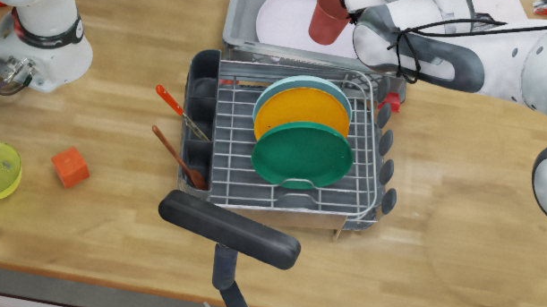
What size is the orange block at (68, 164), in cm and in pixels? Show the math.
Actual span ≈ 7.0 cm
Edge pixels: (61, 151), (79, 182)
Span in the image = √((79 - 61)² + (182 - 151)²) = 36 px
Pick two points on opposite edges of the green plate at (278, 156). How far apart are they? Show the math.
Actual span ≈ 18.4 cm
Edge pixels: (252, 149), (353, 157)
Span in the image = √((353 - 252)² + (157 - 149)²) = 101 px
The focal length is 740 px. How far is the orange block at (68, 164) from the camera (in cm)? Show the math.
Distance = focal length × actual span / span in the image = 740 × 7.0 / 36 = 143.9 cm
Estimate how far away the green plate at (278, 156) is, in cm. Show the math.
Distance = focal length × actual span / span in the image = 740 × 18.4 / 101 = 134.8 cm
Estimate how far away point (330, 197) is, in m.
1.42
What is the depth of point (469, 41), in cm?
93.4
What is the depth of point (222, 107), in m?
1.49
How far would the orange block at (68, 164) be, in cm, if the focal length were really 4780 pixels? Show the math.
Distance = focal length × actual span / span in the image = 4780 × 7.0 / 36 = 929.4 cm
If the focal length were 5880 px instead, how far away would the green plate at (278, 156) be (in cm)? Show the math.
Distance = focal length × actual span / span in the image = 5880 × 18.4 / 101 = 1071.2 cm
